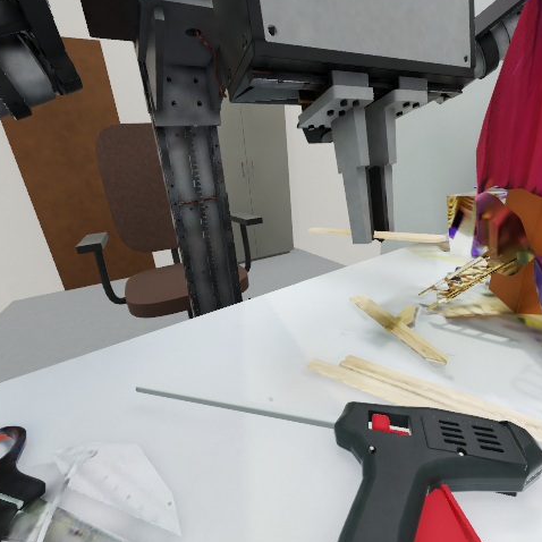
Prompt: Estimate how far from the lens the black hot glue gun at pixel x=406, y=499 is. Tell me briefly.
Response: 0.113 m or so.

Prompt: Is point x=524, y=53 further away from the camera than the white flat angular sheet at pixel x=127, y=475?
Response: yes

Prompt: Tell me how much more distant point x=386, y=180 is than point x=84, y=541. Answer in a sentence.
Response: It's 0.049 m farther away.

